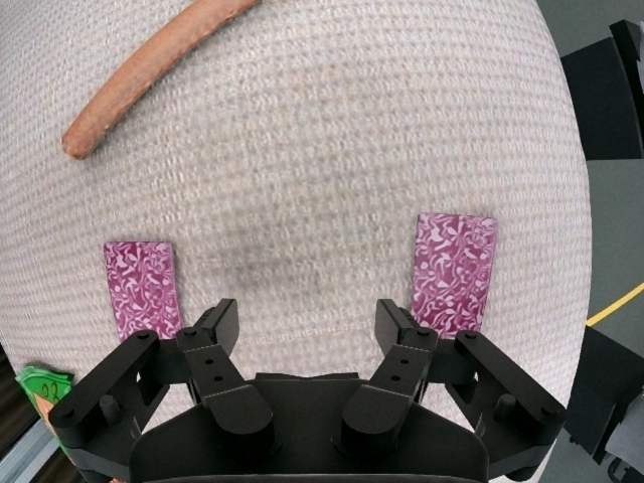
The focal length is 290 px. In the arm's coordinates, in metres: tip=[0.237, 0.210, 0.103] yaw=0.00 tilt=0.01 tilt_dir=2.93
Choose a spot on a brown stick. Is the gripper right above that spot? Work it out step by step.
Brown stick: pixel (187, 37)
Spot straight below the gripper: (307, 295)
Error right in the picture ≈ -0.072 m
Error up in the picture ≈ 0.158 m
Picture right, in the arm's axes = (cos(yaw), sin(yaw)) = (cos(0.00), sin(0.00)) = (1.000, 0.000)
Picture up, in the arm's axes = (-sin(yaw), cos(yaw)) = (0.000, 1.000)
Move = error right * picture right + error up * picture up = -0.072 * (1.000, 0.000) + 0.158 * (0.000, 1.000) = (-0.072, 0.158) m
New position = tip + move = (0.237, 0.210) + (-0.072, 0.158) = (0.165, 0.368) m
Distance to move = sqrt((-0.072)^2 + 0.158^2) = 0.174 m
Lined up (within 0.02 m)? 0.174 >= 0.02, so no
